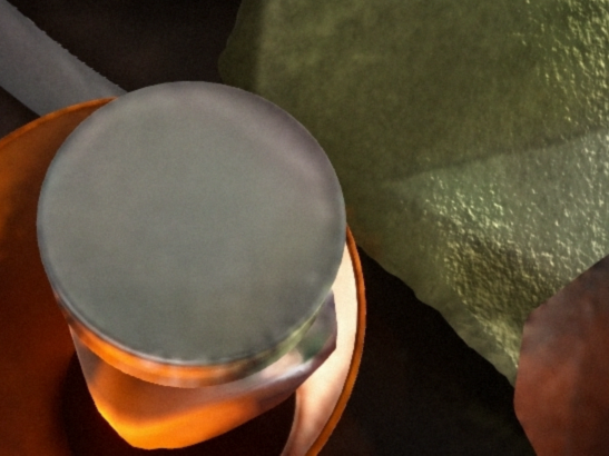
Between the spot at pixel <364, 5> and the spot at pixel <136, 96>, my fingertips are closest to the spot at pixel <136, 96>.
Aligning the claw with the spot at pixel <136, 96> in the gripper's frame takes 0.8 centimeters to the left and 2.0 centimeters up.
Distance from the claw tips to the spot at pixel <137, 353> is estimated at 1.5 centimeters.
